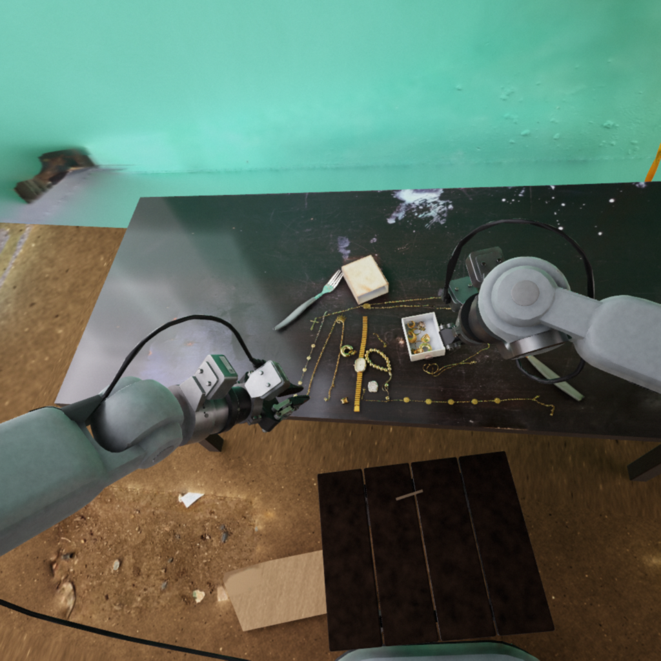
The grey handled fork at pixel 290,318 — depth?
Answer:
Around 978 millimeters.
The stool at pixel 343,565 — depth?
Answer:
Around 965 millimeters.
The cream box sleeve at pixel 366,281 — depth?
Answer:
Around 971 millimeters.
